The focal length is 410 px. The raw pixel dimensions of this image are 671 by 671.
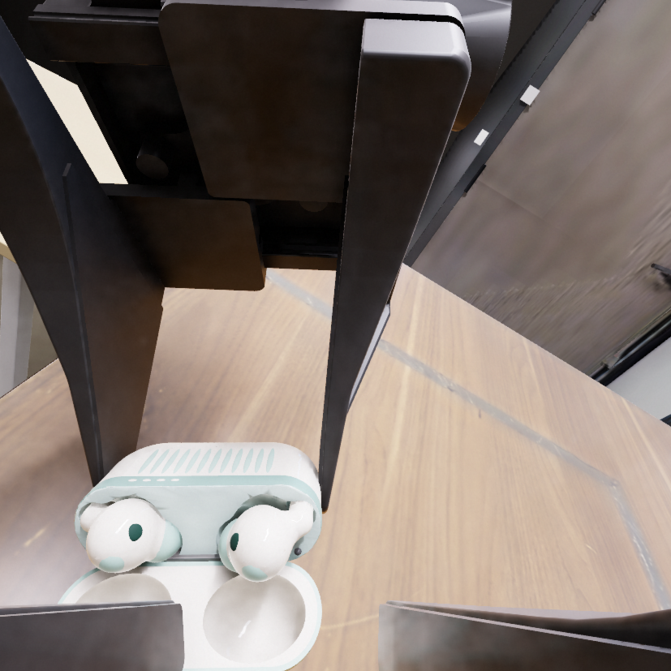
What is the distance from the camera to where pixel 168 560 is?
0.104 metres

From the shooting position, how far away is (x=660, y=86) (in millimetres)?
1314

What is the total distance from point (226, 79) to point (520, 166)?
67.51 inches

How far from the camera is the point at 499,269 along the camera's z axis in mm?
1754

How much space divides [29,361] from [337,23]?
1.367 metres

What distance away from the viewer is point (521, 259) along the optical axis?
1.710 m

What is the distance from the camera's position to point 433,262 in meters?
1.800

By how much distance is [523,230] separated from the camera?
1646 mm

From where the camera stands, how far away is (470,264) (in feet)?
5.799

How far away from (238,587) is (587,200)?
5.999 ft

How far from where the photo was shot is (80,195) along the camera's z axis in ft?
0.326

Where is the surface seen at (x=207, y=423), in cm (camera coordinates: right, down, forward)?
(-7.8, 5.3, 25.2)

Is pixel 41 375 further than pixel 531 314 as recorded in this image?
No

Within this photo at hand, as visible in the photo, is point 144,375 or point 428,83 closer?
point 428,83

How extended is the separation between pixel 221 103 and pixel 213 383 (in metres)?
0.210

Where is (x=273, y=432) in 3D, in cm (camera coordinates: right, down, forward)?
(-4.0, 6.2, 27.1)

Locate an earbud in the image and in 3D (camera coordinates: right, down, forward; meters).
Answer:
[272,540], at (-0.014, 0.044, 0.091)

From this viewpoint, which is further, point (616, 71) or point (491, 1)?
point (616, 71)
